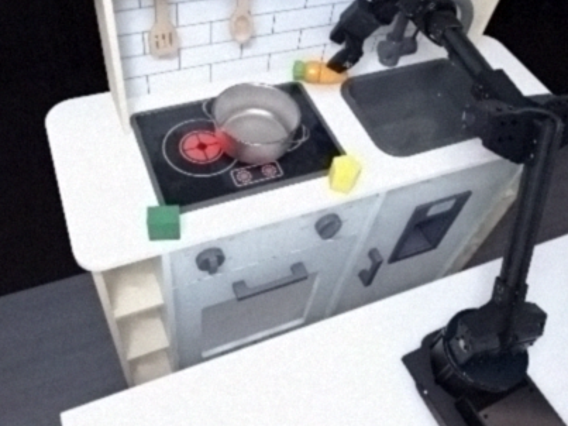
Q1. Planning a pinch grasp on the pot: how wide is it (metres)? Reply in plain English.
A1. The pot has a width of 0.124 m.

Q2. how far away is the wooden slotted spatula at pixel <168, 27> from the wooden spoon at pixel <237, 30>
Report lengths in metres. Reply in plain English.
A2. The direct distance between the wooden spoon at pixel <237, 30> and the wooden slotted spatula at pixel <168, 27> works out to 0.101 m.

